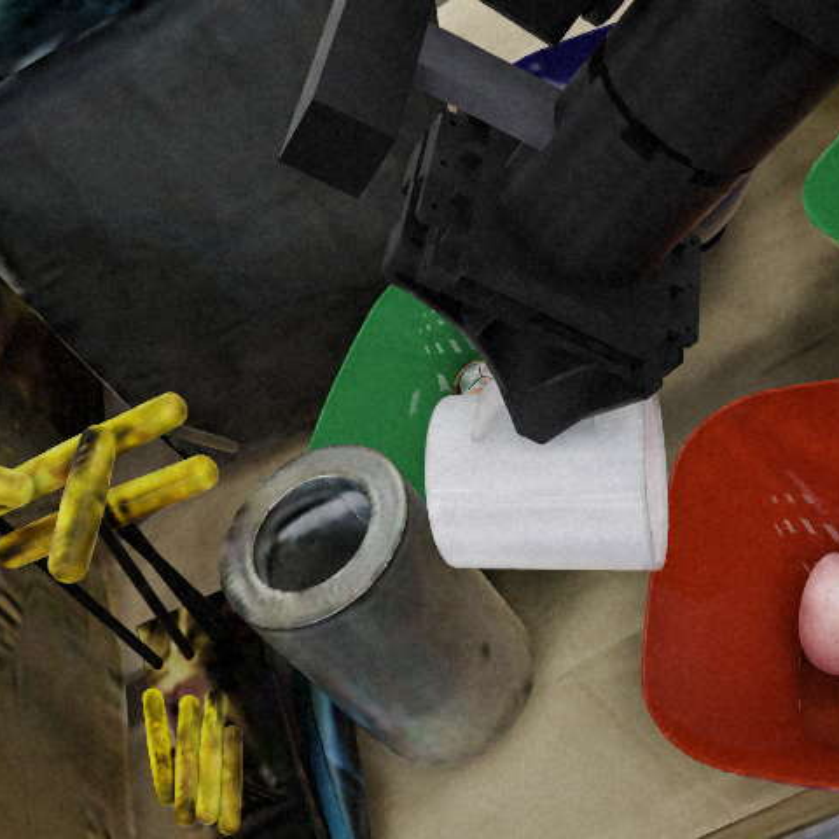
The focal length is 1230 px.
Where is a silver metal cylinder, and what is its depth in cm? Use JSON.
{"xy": [310, 595], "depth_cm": 55.9}
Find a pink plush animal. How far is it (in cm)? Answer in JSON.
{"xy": [824, 600], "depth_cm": 55.7}
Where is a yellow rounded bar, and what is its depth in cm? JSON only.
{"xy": [203, 472], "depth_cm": 60.8}
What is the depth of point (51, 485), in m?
0.63
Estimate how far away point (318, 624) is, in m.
0.55
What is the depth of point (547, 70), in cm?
86.4
